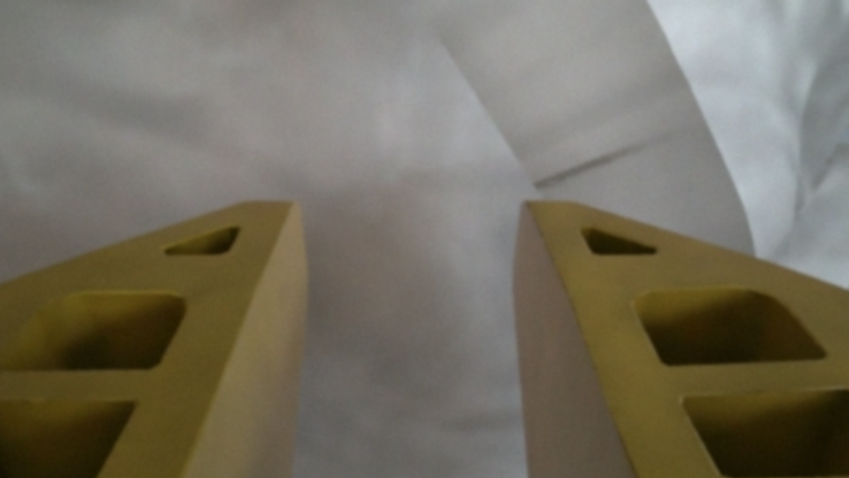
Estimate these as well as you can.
point (158,205) distance (gripper tips): 0.047 meters.
measured fingertip distance to point (41,152): 0.068 meters.
